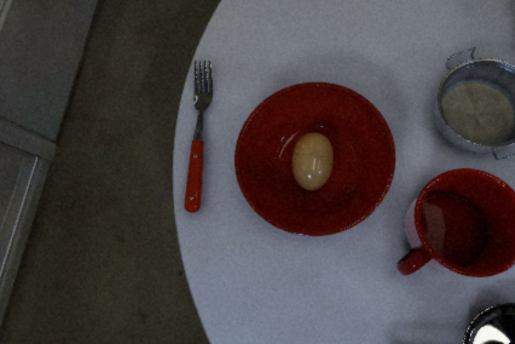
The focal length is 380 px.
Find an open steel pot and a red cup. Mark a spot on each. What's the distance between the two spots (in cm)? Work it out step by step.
Open steel pot: pixel (492, 93), depth ≈ 43.1 cm
Red cup: pixel (469, 236), depth ≈ 38.8 cm
Difference across the image ≈ 16.1 cm
Depth difference = 43.1 − 38.8 = 4.3 cm
Total distance = √(difference across the image² + depth difference²) = √(16.1² + 4.3²) = 16.7 cm
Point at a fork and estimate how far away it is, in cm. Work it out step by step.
Position in the image: (198, 98)
Opposite edges: (193, 213), (205, 60)
Size in pixels = √((205 − 193)² + (213 − 60)²) = 153 px
True size ≈ 19.6 cm
Depth = focal length × true size ÷ size in pixels = 380 × 19.6 ÷ 153 = 48.7 cm
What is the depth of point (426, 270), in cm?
38.8
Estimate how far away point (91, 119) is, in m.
1.380
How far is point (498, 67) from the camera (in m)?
0.405
